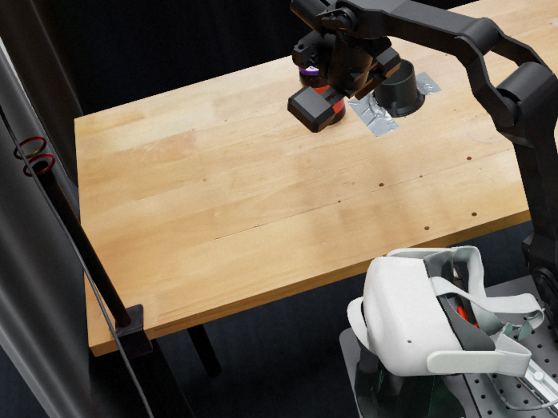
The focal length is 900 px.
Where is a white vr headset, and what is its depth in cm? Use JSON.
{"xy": [409, 306], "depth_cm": 108.1}
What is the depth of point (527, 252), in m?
1.171
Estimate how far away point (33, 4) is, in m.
2.152
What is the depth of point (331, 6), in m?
1.192
